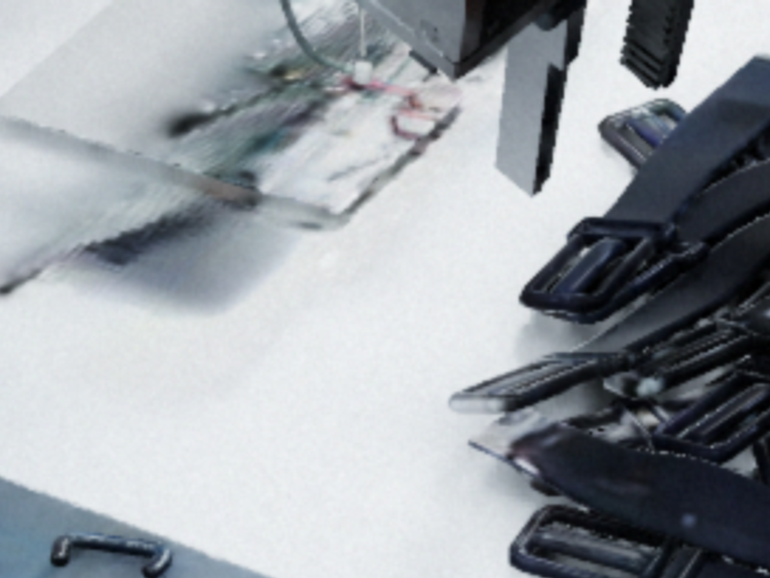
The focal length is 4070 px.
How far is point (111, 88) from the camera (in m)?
1.105
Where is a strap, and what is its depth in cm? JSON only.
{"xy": [731, 503], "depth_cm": 93.2}
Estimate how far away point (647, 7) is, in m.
0.961
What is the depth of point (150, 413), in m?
1.000
